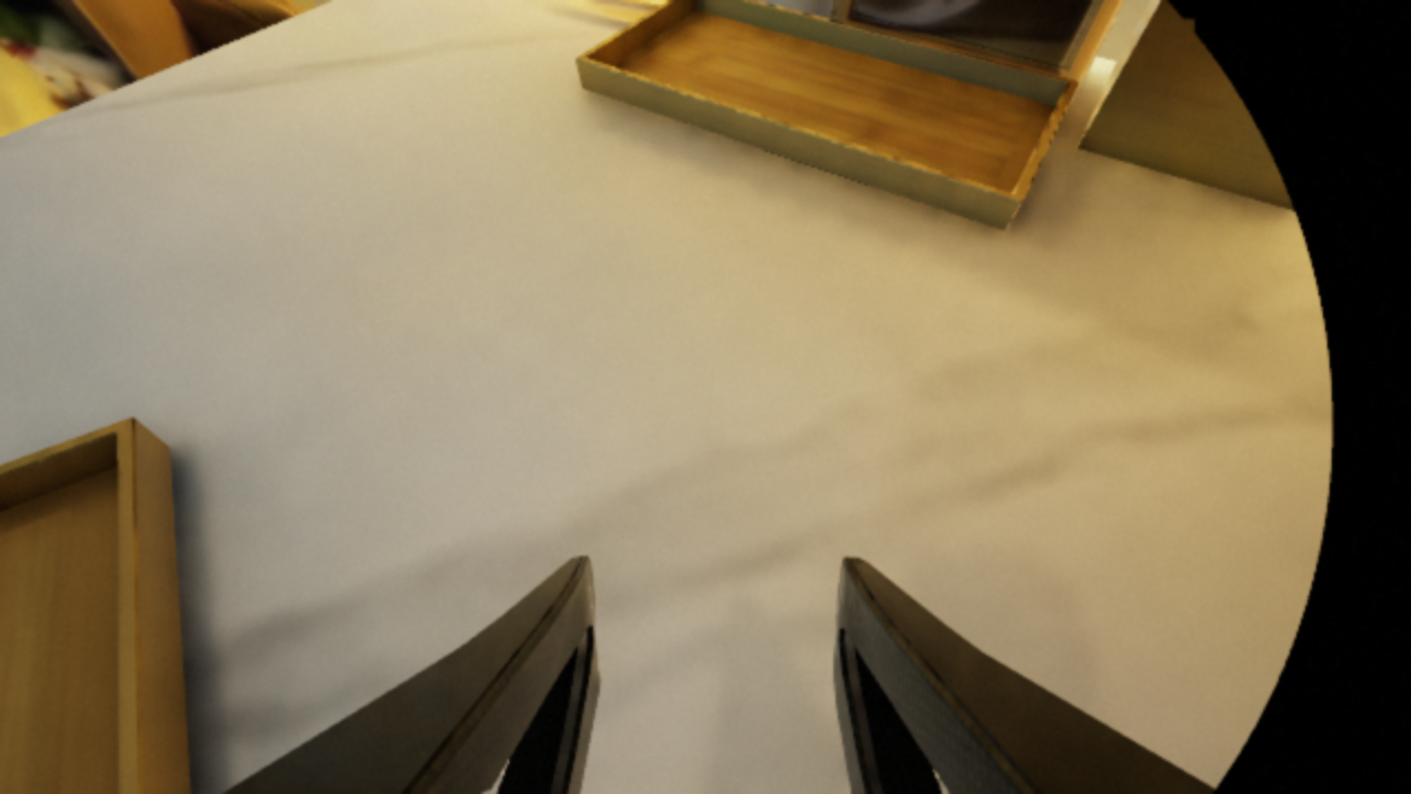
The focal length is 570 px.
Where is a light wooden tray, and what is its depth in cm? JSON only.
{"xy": [812, 98], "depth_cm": 36.4}
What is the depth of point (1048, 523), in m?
0.203
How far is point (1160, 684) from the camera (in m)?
0.173
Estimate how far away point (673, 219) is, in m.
0.301
